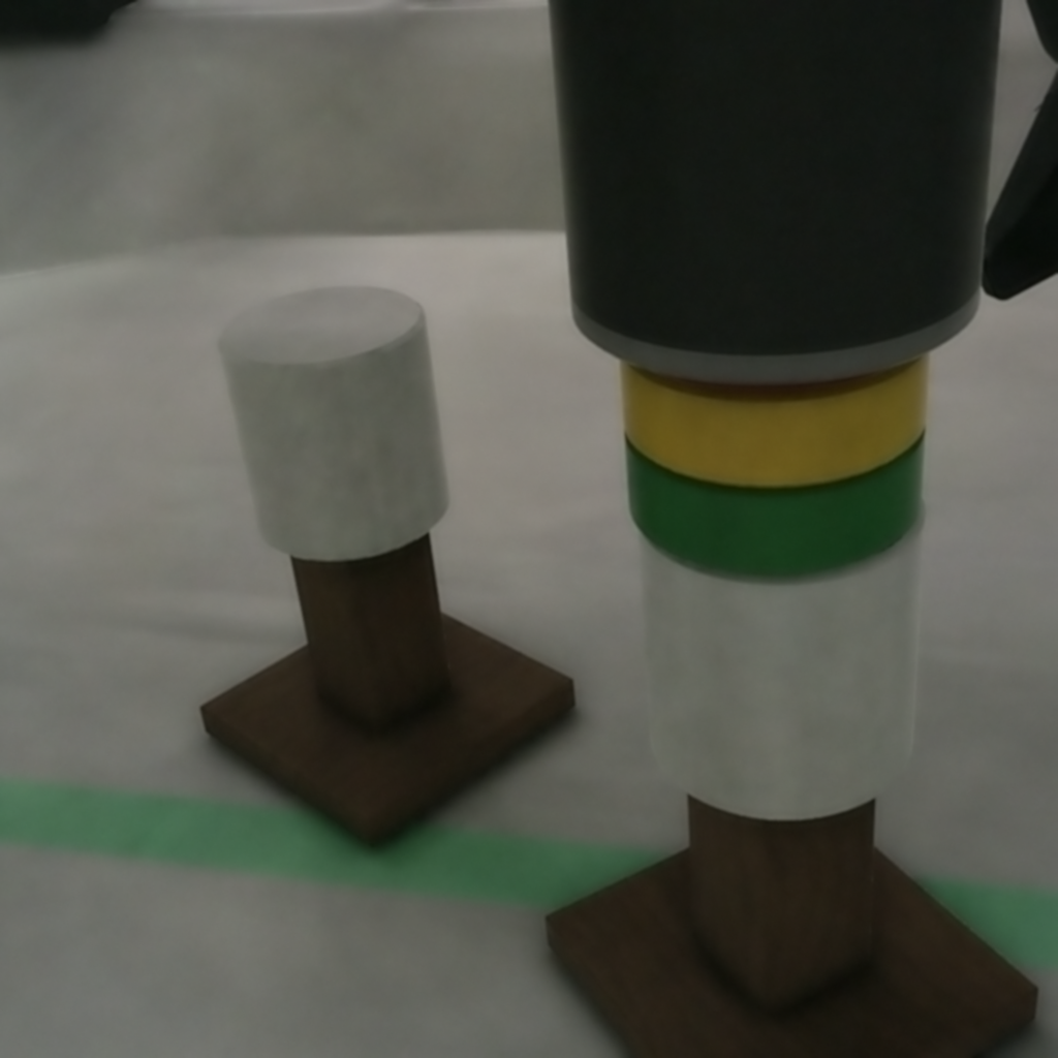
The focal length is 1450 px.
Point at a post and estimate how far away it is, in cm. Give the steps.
Location: (364, 734)
Opposite edges: (233, 319), (430, 807)
Size in pixels = √((430 - 233)² + (807 - 319)²) = 526 px
True size ≈ 10.5 cm
Depth = focal length × true size / size in pixels = 1450 × 10.5 / 526 = 28.9 cm
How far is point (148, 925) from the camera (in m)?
0.279
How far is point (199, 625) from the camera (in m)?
0.368
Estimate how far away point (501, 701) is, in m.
0.316
